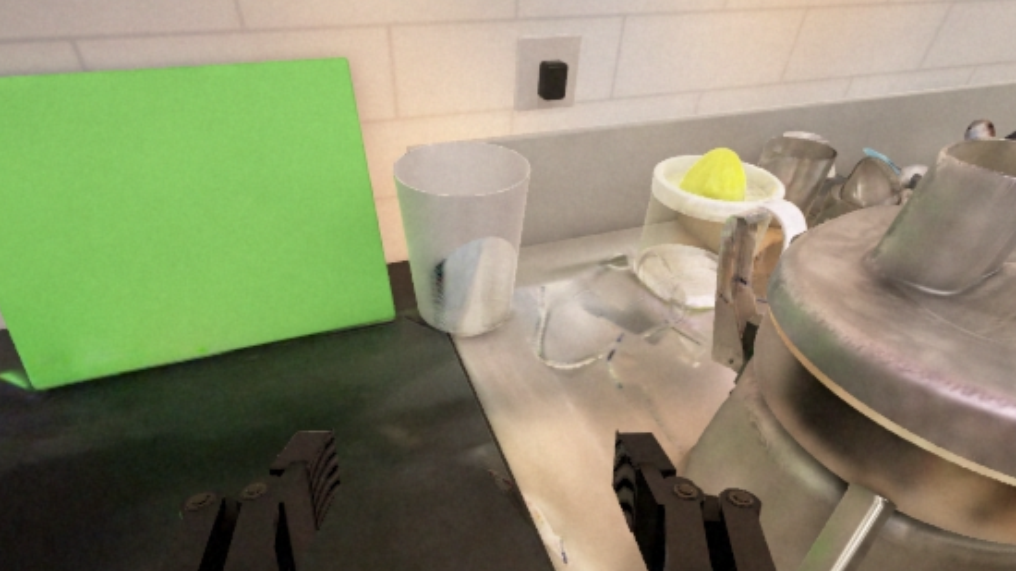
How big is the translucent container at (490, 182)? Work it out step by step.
Physical size ≈ 23.0 cm
Edge pixels: (460, 142), (460, 334)
Apparent size = 334 - 142 = 192 px
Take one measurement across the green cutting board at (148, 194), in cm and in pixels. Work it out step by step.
Physical size ≈ 29.9 cm
Edge pixels: (125, 70), (179, 359)
Apparent size = √((179 - 125)² + (359 - 70)²) = 294 px
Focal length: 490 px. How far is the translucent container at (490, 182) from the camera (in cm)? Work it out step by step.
Distance = focal length × physical size / apparent size = 490 × 23.0 / 192 = 58.7 cm
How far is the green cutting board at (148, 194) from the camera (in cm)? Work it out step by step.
Distance = focal length × physical size / apparent size = 490 × 29.9 / 294 = 49.8 cm
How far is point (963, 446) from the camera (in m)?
0.202
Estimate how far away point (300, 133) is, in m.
0.541
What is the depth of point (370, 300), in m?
0.608
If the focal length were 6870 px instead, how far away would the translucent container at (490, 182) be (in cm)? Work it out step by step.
Distance = focal length × physical size / apparent size = 6870 × 23.0 / 192 = 823.0 cm
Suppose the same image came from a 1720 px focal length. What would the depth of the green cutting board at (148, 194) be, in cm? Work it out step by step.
Distance = focal length × physical size / apparent size = 1720 × 29.9 / 294 = 174.9 cm
